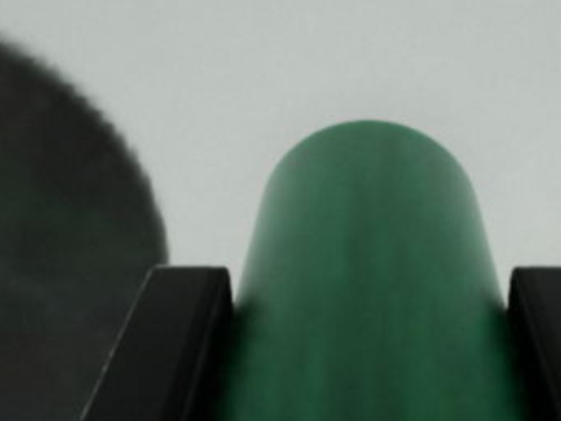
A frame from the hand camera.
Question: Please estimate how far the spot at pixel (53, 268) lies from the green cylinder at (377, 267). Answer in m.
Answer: 0.105 m

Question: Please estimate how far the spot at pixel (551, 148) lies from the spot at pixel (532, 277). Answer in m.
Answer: 0.078 m

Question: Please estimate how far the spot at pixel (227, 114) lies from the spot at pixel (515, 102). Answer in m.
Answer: 0.049 m

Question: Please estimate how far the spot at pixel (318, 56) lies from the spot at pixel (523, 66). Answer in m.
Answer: 0.034 m

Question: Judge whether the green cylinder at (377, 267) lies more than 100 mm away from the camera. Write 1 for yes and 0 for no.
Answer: 0

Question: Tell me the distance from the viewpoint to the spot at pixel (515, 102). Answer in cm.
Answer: 14.0 cm

